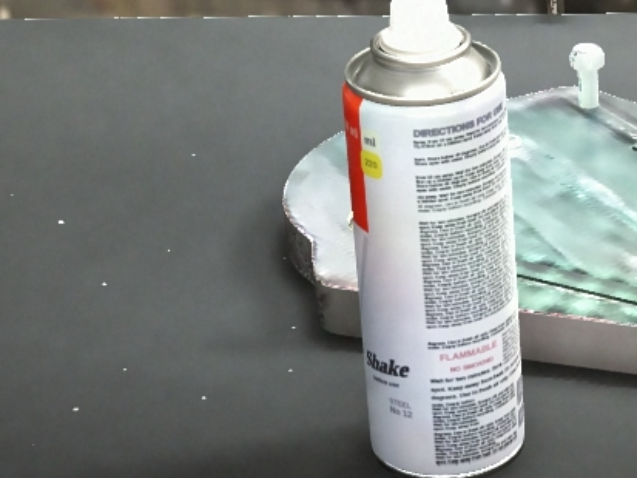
Comparing how far the point at column 313, row 343 and the point at column 528, row 33 are from the camera, the nearer is the point at column 313, row 343.
The scene depth at the point at column 77, row 417 is 1.043 m.
Relative to the camera, the point at column 409, row 218 sits at a depth of 0.937 m.
In the comparison between the point at column 566, row 25 and the point at column 296, row 461, the closer to the camera is the point at column 296, row 461.
The point at column 293, row 70 appears at a camera distance of 1.297 m.
